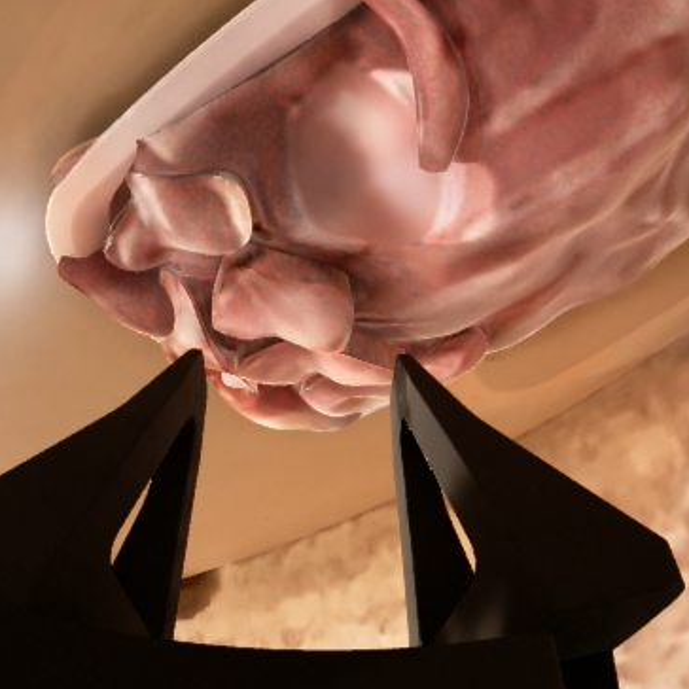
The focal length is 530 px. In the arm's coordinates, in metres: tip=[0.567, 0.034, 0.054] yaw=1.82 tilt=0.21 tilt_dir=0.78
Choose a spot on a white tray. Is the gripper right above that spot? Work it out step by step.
White tray: at (282, 10)
Going straight down, the gripper lands at: (293, 315)
Gap right in the image ≈ -0.002 m
Gap up in the image ≈ 0.071 m
Image right, in the arm's axes = (cos(yaw), sin(yaw)) = (cos(1.82), sin(1.82)) = (-0.247, 0.969)
Image up, in the arm's axes = (-sin(yaw), cos(yaw)) = (-0.969, -0.247)
Move = gap right × image right + gap up × image up = -0.002 × (-0.247, 0.969) + 0.071 × (-0.969, -0.247) = (-0.068, -0.019) m
New position = tip + move = (0.567, 0.034) + (-0.068, -0.019) = (0.499, 0.015) m
Distance to move = √((-0.068)² + (-0.019)²) = 0.071 m
Lined up (within 0.02 m)? 0.071 ≥ 0.02, so no
